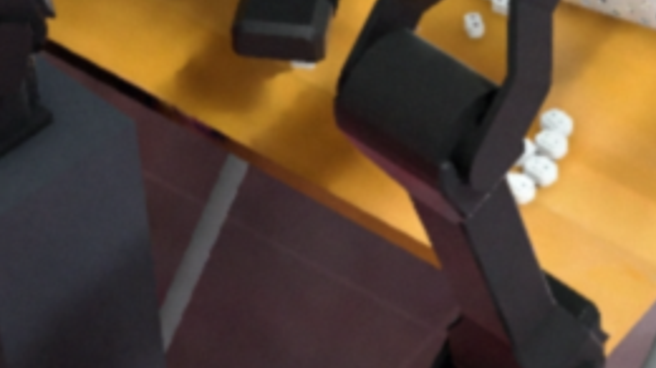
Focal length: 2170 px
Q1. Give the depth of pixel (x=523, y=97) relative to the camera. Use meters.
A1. Depth: 0.97 m.

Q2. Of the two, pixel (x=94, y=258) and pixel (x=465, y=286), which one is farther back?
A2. The more distant is pixel (x=94, y=258).

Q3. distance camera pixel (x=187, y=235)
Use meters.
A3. It's roughly 2.12 m from the lens.

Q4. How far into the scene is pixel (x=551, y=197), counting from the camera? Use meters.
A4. The depth is 1.45 m.

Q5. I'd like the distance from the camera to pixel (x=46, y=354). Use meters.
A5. It's 1.57 m away.

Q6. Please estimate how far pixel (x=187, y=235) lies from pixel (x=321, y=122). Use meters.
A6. Just about 0.64 m.

